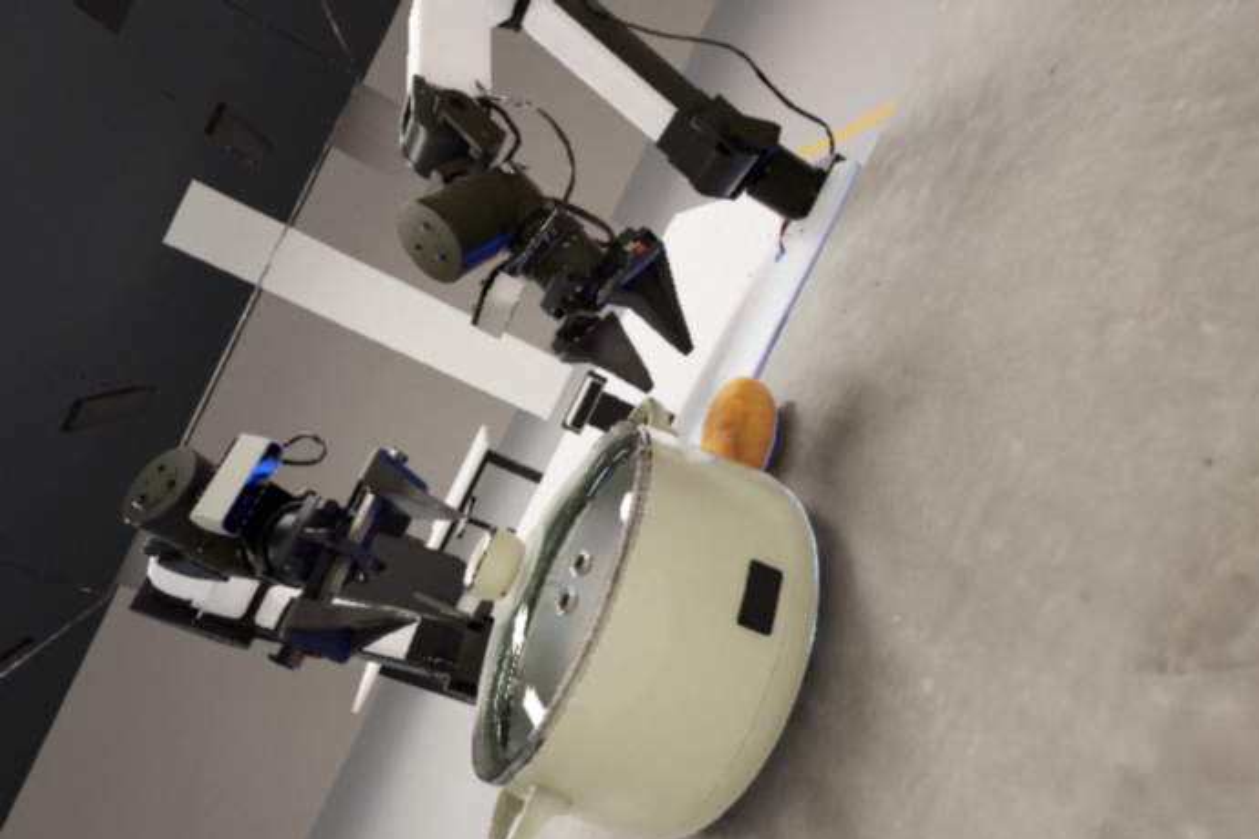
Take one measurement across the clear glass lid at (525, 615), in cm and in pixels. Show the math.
Real size ≈ 20.4 cm
Edges: (472, 749), (595, 443)
Apparent size = √((595 − 472)² + (749 − 443)²) = 330 px
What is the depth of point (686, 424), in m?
0.876
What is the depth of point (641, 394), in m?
1.100
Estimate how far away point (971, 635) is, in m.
0.358
